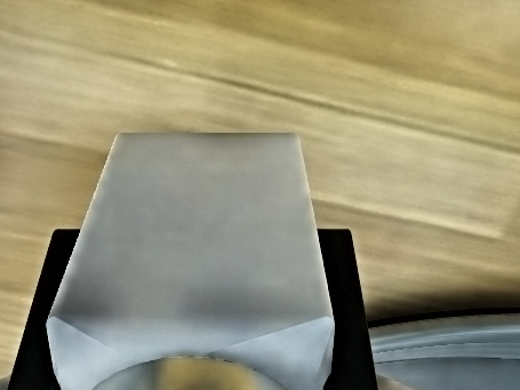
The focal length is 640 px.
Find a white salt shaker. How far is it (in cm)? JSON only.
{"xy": [210, 333], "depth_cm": 7.4}
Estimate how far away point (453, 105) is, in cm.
16.1
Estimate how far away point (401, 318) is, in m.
0.19
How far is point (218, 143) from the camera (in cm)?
11.5
